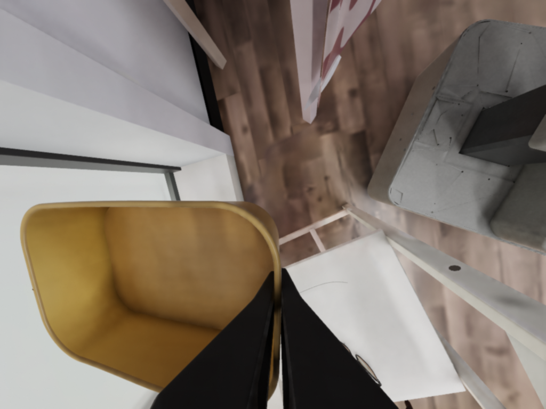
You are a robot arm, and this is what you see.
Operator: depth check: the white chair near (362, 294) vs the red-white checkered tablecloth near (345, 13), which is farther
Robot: The white chair is further away.
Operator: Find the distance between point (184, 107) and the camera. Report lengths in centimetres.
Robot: That's 61 centimetres.
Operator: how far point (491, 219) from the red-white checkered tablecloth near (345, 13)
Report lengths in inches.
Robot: About 25 inches, straight-line.
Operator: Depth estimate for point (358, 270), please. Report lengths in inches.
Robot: Point (358, 270) sits about 15 inches away.
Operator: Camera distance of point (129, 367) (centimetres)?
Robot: That's 11 centimetres.
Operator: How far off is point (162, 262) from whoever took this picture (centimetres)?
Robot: It's 14 centimetres away.
